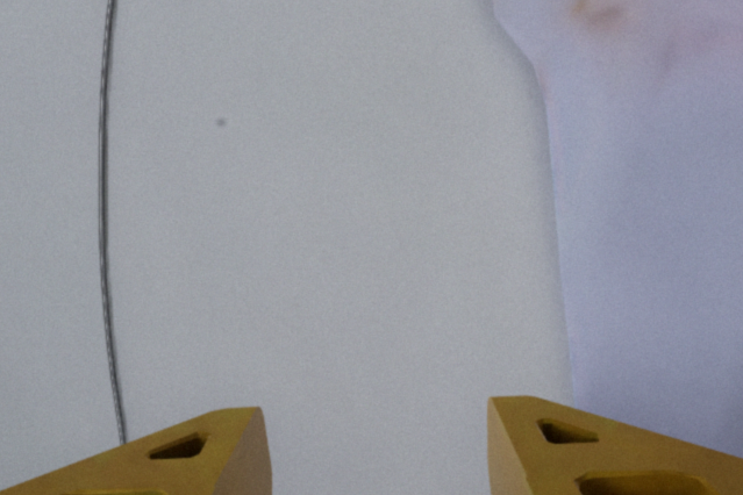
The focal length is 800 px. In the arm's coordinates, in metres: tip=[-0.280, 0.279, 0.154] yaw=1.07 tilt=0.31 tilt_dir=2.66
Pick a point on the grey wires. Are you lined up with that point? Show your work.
Grey wires: at (109, 18)
Spot straight below the gripper: (379, 263)
Error right in the image ≈ -0.051 m
Error up in the image ≈ 0.054 m
Image right, in the arm's axes = (cos(yaw), sin(yaw)) = (cos(1.07), sin(1.07)) = (0.480, 0.877)
Image up, in the arm's axes = (-sin(yaw), cos(yaw)) = (-0.877, 0.480)
Move = error right × image right + error up × image up = -0.051 × (0.480, 0.877) + 0.054 × (-0.877, 0.480) = (-0.072, -0.019) m
Target = tip + move = (-0.280, 0.279) + (-0.072, -0.019) = (-0.352, 0.260) m
Length of the move = √((-0.072)² + (-0.019)²) = 0.074 m
Lined up (within 0.02 m)? 0.074 ≥ 0.02, so no
